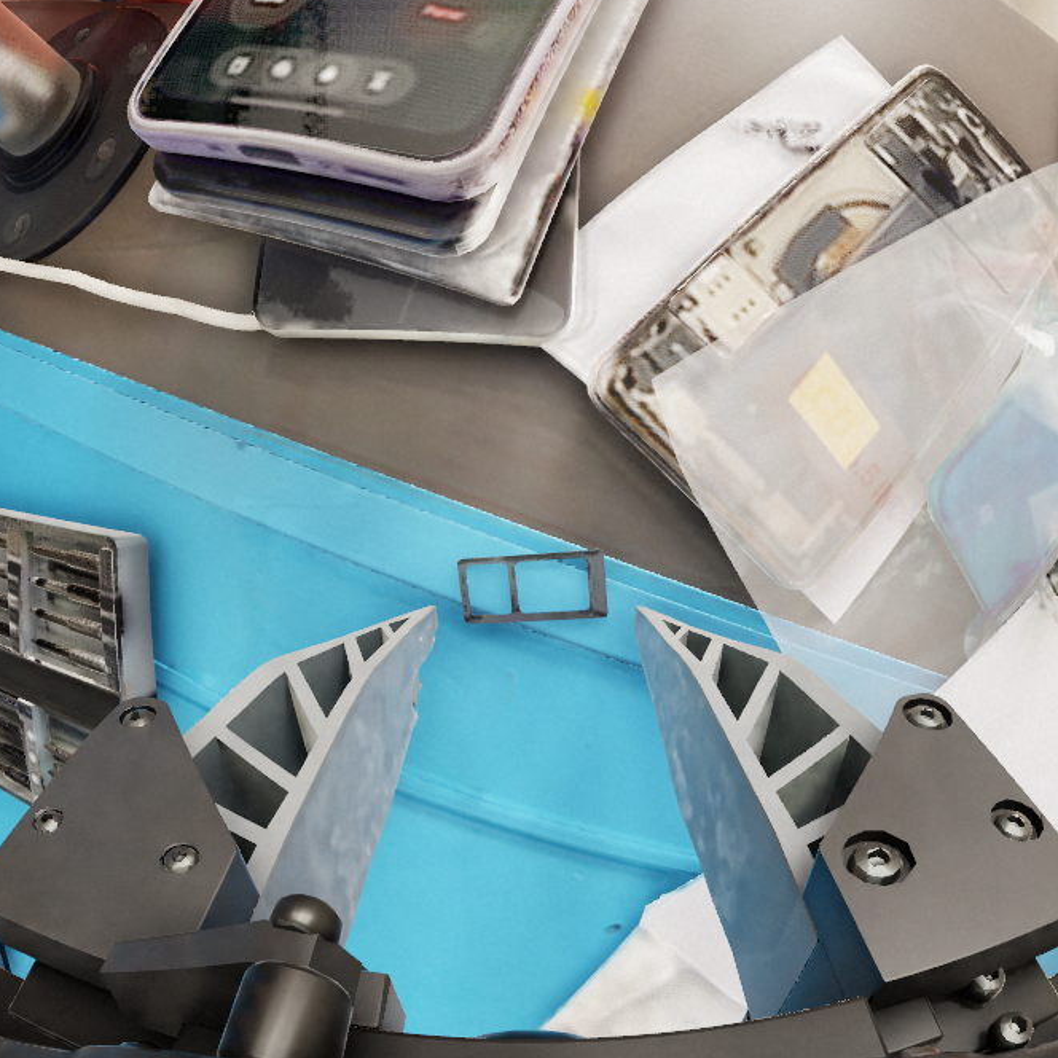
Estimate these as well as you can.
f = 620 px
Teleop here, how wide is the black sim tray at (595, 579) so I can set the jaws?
14 mm.
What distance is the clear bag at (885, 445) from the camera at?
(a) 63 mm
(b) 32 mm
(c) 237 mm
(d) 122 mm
d
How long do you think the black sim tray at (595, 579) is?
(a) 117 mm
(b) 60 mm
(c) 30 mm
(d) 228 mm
c
